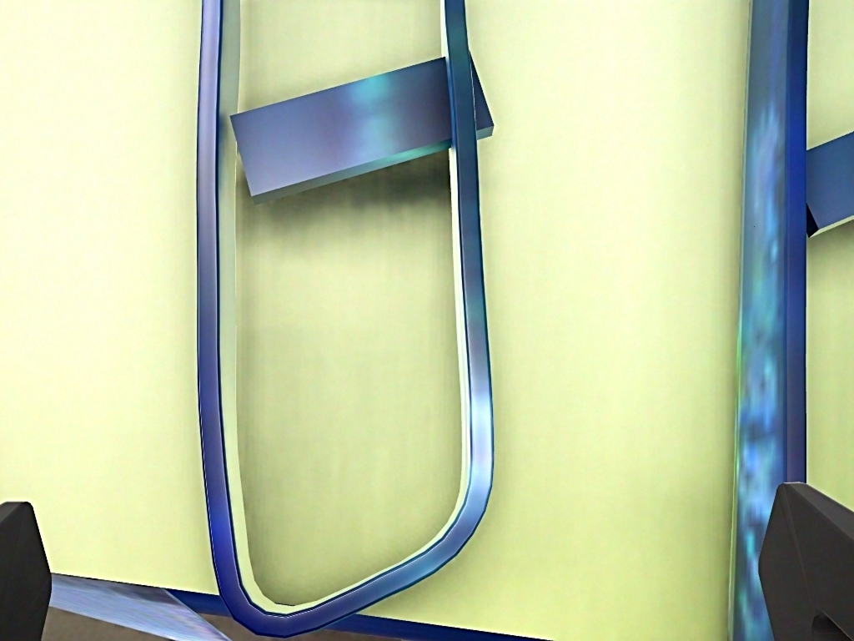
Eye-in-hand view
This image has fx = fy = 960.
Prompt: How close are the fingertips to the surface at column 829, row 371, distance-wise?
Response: 131 mm.

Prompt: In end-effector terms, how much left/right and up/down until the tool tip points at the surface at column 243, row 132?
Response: Left: 31 mm, then up: 14 mm.

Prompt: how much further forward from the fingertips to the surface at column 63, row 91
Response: 129 mm.

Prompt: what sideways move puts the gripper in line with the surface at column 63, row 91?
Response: Left: 76 mm.

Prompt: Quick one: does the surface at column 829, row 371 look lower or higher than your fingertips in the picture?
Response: Higher.

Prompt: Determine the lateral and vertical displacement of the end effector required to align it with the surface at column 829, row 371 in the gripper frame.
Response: Right: 92 mm, then down: 37 mm.

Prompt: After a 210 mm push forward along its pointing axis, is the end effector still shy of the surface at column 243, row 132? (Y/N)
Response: N.

